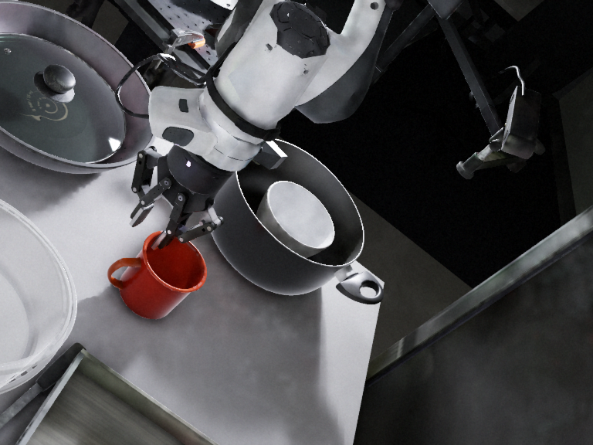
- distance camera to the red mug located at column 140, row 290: 909 mm
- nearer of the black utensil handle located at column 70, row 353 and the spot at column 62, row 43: The black utensil handle located at column 70, row 353
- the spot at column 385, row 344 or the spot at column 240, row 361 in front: The spot at column 240, row 361
